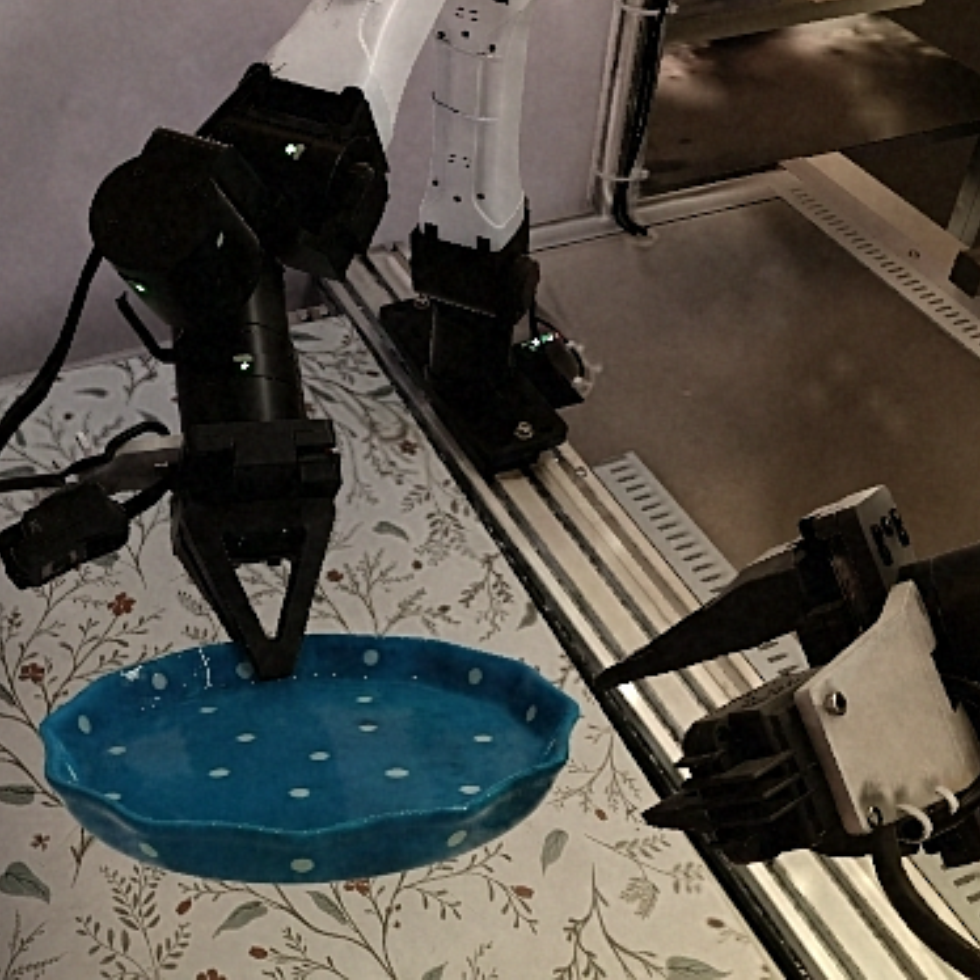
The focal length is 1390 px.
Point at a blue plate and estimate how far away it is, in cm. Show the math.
Location: (192, 763)
Edges: (44, 778), (571, 740)
Apparent size = sqrt((571 - 44)**2 + (778 - 740)**2) = 528 px
Real size ~ 18.2 cm
Distance from the camera = focal length * real size / apparent size = 1390 * 18.2 / 528 = 47.9 cm
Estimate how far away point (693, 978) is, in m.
0.727
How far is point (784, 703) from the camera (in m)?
0.330
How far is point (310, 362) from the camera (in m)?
1.118
